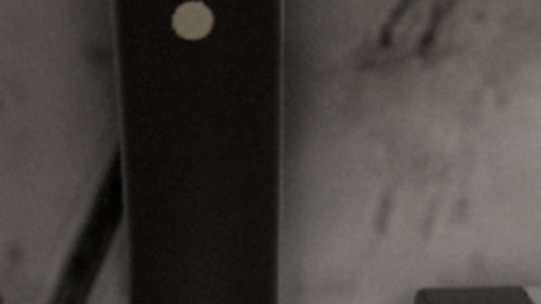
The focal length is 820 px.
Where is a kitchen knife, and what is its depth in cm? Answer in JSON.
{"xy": [180, 295], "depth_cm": 8.0}
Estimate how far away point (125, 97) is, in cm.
8.3
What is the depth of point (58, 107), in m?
0.094
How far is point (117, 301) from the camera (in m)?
0.091
